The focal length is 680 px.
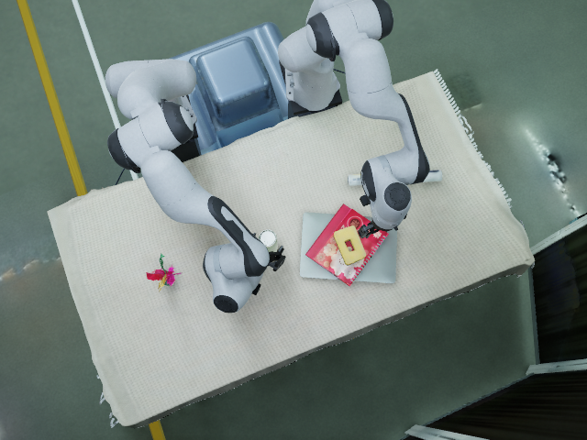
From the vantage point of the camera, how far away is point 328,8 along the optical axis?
168.7 centimetres

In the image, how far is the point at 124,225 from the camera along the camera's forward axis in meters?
2.187

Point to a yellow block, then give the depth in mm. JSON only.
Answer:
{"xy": [356, 255], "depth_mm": 2116}

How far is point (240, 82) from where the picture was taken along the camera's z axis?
2.290 metres

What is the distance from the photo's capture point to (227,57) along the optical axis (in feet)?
7.593

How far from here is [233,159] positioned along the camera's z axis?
7.385 feet

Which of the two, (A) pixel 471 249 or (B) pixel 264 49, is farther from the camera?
(B) pixel 264 49

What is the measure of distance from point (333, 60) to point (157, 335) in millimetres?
1015

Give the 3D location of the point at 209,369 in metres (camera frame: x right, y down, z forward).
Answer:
(-0.257, 0.459, 2.073)

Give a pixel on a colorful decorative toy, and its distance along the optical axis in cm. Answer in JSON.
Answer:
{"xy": [161, 274], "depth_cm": 204.5}

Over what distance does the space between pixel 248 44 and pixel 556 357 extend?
1.619 metres

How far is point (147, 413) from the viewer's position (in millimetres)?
2036

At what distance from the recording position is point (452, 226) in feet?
7.223

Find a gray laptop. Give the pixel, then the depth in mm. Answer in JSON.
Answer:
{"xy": [308, 235], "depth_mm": 2172}

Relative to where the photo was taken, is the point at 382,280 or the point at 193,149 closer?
the point at 382,280

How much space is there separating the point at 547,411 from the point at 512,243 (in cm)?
57.1

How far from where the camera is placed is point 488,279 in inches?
86.47

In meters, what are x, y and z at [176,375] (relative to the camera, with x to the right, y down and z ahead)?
(-0.357, 0.475, 2.067)

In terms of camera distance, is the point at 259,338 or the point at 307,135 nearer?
the point at 259,338

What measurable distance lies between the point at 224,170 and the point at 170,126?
0.622 metres
